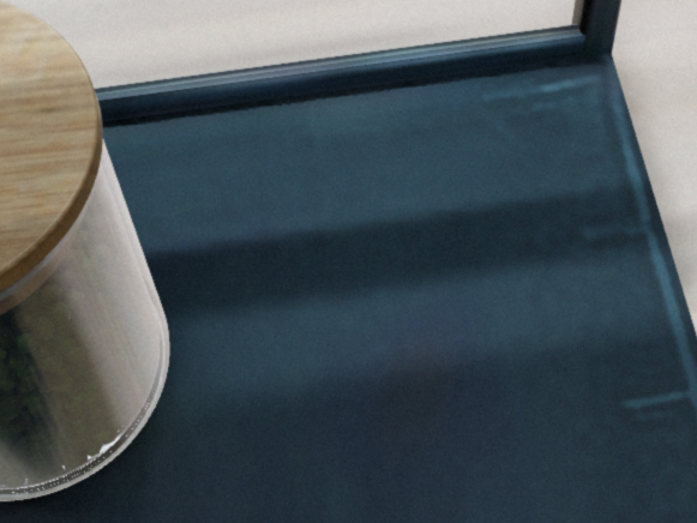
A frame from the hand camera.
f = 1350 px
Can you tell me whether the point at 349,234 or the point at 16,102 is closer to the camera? point at 16,102
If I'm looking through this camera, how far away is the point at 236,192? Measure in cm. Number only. 32.6
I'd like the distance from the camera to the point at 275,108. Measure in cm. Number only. 33.8
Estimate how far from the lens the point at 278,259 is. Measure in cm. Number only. 31.5
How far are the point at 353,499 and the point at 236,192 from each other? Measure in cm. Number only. 8.4
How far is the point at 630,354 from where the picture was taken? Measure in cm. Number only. 29.7
